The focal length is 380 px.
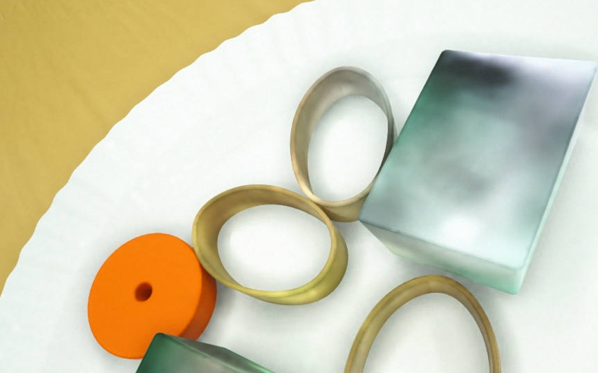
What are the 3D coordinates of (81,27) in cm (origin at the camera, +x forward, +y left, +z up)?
(21.6, 11.7, 8.5)

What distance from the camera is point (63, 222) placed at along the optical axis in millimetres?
125

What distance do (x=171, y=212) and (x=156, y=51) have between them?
0.296 ft

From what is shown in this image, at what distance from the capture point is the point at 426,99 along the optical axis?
3.17 inches

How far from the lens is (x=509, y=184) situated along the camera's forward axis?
0.066m

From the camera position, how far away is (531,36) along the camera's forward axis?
103mm

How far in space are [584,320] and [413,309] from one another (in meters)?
0.035

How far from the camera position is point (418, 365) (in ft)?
0.276

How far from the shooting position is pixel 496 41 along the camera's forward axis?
0.107 meters

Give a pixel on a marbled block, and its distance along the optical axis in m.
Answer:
[502, 134], 0.071 m

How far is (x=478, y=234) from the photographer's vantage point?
0.064m

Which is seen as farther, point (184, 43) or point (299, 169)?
point (184, 43)

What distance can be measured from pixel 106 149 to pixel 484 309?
126 mm

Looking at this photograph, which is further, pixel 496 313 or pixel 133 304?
pixel 133 304

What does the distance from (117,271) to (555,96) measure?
11.4 cm

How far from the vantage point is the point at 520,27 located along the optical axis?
105 mm

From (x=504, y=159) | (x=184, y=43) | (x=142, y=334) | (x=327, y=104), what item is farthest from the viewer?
(x=184, y=43)

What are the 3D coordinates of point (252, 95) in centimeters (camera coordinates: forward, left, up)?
(13.2, 1.5, 3.0)
